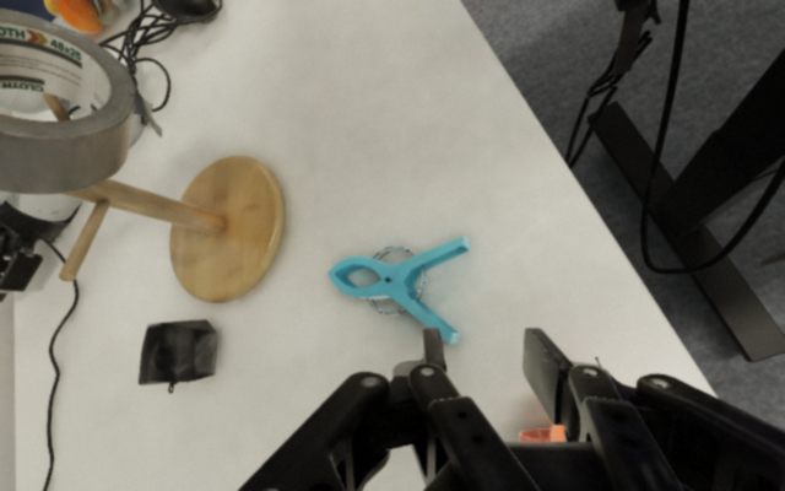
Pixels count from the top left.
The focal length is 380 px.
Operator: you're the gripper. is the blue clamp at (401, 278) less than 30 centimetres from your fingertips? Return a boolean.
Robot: true
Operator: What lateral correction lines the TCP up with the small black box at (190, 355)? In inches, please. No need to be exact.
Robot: left 9 inches
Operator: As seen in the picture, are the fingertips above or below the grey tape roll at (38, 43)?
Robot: below
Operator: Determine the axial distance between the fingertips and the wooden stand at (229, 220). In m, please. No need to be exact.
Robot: about 0.24 metres
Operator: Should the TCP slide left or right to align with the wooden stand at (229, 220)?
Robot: left
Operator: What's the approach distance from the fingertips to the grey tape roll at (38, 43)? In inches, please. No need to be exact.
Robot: about 4 inches
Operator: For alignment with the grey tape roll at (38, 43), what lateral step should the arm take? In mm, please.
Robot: left 262 millimetres
